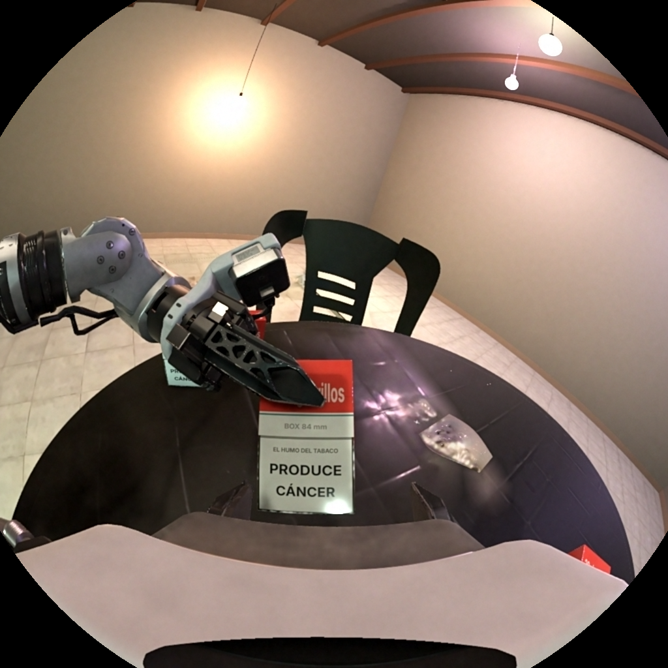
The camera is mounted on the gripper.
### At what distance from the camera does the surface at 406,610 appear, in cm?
1.0cm

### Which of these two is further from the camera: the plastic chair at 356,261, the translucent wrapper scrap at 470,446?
The plastic chair

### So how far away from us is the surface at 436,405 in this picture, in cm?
40.3cm

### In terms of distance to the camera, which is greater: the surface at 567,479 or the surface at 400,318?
The surface at 400,318

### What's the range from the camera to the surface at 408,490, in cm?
26.2cm

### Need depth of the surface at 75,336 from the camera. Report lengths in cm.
111.3cm

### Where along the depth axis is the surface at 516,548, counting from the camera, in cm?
1.3cm

